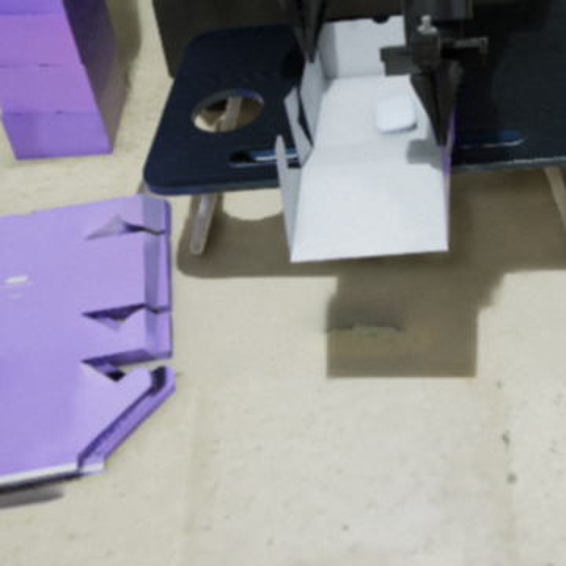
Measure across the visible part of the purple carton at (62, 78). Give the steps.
True span ≈ 19.9 cm
Opposite edges: (0, 109), (119, 50)
Span in pixels = sqrt((119 - 0)^2 + (109 - 50)^2) = 133 px
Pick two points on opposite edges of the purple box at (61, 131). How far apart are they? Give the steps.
True span ≈ 18.6 cm
Opposite edges: (14, 154), (125, 100)
Span in pixels = sqrt((125 - 14)^2 + (154 - 100)^2) = 123 px
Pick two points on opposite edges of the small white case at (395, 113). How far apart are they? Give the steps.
True span ≈ 4.6 cm
Opposite edges: (375, 119), (414, 109)
Span in pixels = sqrt((414 - 375)^2 + (119 - 109)^2) = 40 px
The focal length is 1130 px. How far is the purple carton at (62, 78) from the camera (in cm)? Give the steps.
Distance = focal length * true span / span in pixels = 1130 * 19.9 / 133 = 169.1 cm
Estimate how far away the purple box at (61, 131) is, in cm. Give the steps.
Distance = focal length * true span / span in pixels = 1130 * 18.6 / 123 = 170.9 cm
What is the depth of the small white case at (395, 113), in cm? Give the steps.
Distance = focal length * true span / span in pixels = 1130 * 4.6 / 40 = 129.9 cm
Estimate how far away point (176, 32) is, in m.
1.614
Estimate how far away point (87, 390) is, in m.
1.258
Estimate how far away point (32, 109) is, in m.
1.568
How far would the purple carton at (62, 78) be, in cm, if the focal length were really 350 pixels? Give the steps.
Distance = focal length * true span / span in pixels = 350 * 19.9 / 133 = 52.4 cm
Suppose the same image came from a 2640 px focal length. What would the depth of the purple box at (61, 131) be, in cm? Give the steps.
Distance = focal length * true span / span in pixels = 2640 * 18.6 / 123 = 399.2 cm
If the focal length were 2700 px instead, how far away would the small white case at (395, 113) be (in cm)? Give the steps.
Distance = focal length * true span / span in pixels = 2700 * 4.6 / 40 = 310.5 cm
